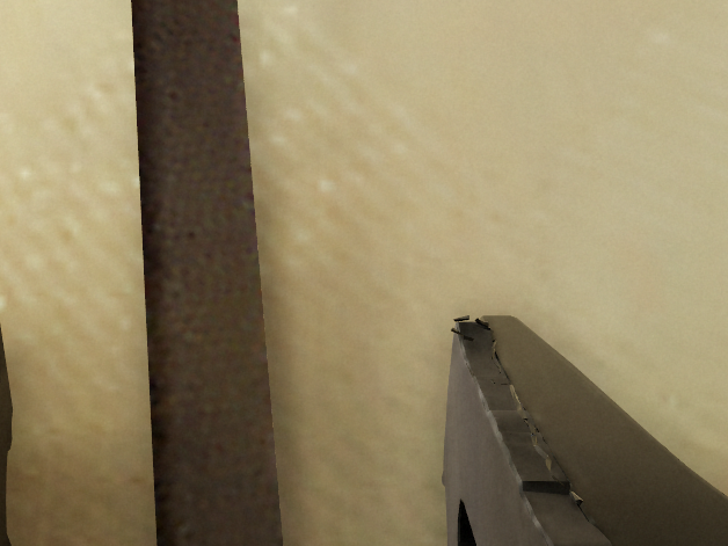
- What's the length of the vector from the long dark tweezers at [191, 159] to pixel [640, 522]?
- 0.058 m
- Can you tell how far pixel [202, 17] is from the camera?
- 0.112 m
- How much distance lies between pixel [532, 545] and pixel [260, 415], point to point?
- 0.041 m
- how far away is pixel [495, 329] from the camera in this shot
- 0.092 m
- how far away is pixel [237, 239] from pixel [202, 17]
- 0.021 m
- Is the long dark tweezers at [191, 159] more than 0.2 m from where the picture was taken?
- No
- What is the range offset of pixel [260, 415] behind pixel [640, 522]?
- 0.039 m
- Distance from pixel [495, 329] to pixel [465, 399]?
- 0.009 m
